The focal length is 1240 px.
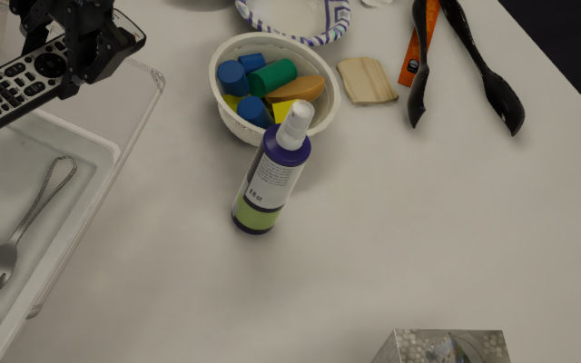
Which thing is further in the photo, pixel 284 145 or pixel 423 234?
pixel 423 234

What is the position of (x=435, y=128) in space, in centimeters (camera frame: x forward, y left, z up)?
(151.2, -17.6, 6.5)

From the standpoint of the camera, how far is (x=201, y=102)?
56.31 inches

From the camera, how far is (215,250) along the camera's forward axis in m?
1.315

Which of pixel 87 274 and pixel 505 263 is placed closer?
pixel 87 274

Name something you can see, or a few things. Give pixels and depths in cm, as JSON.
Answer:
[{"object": "green block", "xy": [259, 87], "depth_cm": 140.5}, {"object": "spray bottle", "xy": [253, 207], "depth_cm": 130.0}, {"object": "beige striped slab", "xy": [377, 86], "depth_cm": 151.6}, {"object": "blue block", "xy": [232, 79], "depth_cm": 137.6}, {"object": "silver fork", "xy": [58, 173], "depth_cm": 115.7}]

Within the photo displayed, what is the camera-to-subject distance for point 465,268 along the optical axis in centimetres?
139.8

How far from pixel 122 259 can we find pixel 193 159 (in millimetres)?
161

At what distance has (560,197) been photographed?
150.4 cm

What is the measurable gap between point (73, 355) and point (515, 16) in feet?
6.164

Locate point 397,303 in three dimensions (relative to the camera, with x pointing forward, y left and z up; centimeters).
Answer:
(134.3, -11.5, -13.2)

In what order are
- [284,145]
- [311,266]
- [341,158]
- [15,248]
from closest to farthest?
[15,248] → [284,145] → [311,266] → [341,158]

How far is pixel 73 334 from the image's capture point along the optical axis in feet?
3.972

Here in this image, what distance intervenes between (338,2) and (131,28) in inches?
16.06

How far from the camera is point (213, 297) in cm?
128.1

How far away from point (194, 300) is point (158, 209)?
0.115 m

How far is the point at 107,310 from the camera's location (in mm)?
1236

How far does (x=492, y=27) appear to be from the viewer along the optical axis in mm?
1650
